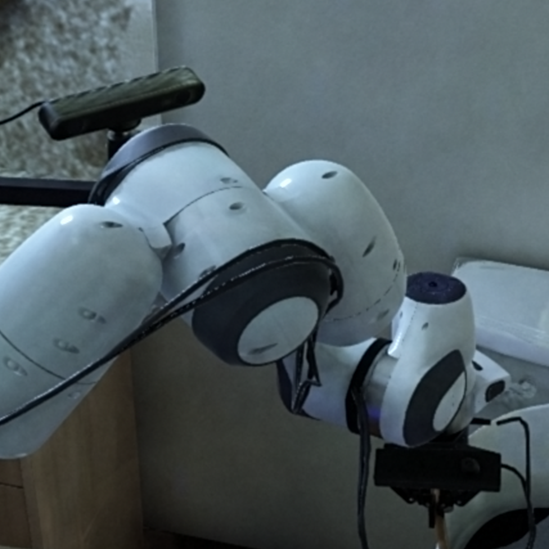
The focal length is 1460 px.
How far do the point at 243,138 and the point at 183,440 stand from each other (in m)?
0.618

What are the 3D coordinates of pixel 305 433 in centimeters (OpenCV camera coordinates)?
(5.1, 26.5, 240.9)

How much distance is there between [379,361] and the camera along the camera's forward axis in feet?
4.676

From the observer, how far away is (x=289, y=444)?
7.975ft

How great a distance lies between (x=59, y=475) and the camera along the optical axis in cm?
217.6

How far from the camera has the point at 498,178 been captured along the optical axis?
2040 millimetres

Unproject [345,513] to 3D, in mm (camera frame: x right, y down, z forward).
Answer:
(121, 411, 2486)

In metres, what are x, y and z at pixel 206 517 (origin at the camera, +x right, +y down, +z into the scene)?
(-0.121, 0.432, 2.584)

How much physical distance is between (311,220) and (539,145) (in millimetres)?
929

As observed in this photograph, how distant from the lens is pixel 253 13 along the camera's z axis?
200.5 cm

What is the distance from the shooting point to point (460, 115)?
200.2 centimetres

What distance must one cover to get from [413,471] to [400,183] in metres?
0.673

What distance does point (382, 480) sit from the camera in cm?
150.9

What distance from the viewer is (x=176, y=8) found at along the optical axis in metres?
2.034

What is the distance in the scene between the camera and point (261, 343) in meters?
1.062
